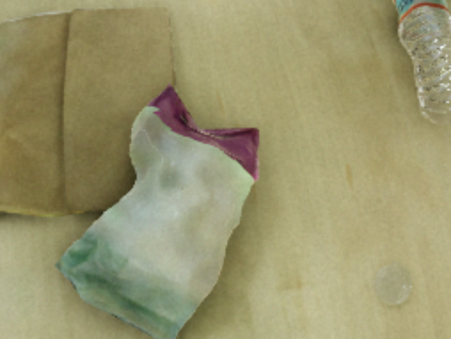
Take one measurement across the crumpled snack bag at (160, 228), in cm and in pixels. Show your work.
True size ~ 12.3 cm
Opposite edges: (112, 315), (215, 129)
Apparent size = sqrt((215 - 112)**2 + (315 - 129)**2) = 213 px
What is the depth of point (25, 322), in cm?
23.1
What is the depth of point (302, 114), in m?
0.300
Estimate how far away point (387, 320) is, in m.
0.250
